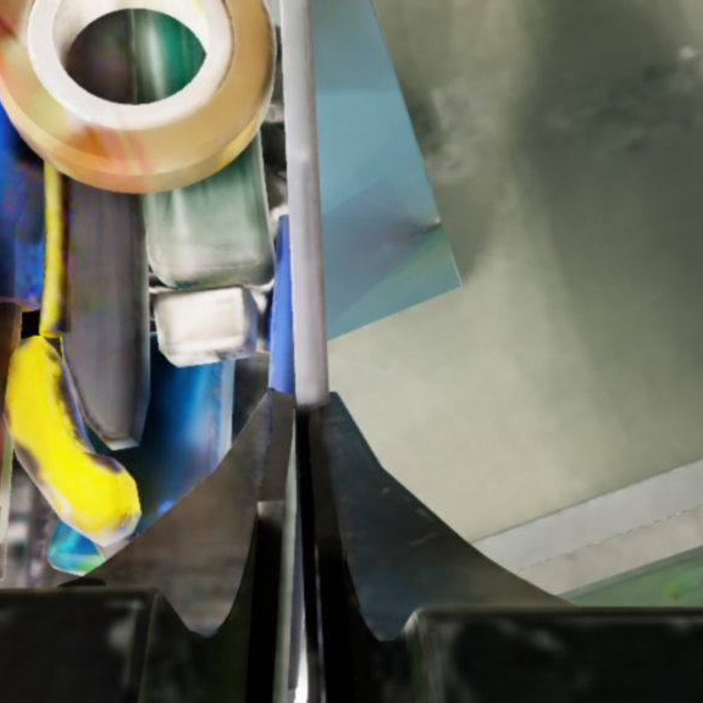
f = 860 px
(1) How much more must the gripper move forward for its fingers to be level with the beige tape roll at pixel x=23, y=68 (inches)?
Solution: 1.8
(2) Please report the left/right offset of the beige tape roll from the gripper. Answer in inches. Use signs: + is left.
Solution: +1.8
